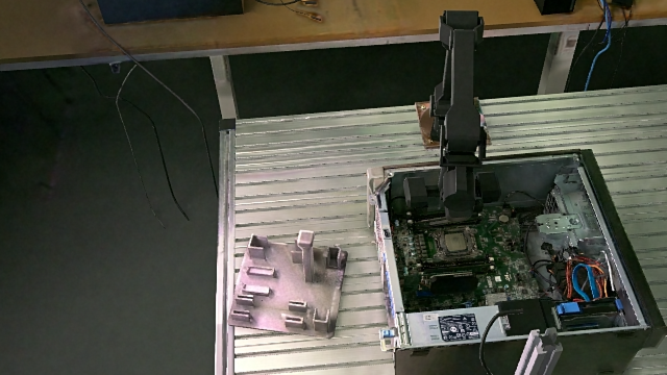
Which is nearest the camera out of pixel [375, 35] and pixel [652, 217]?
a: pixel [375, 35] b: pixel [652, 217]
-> b
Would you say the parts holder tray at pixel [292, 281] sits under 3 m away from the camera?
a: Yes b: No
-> a
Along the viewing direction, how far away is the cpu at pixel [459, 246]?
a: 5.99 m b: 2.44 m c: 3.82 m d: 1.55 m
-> d
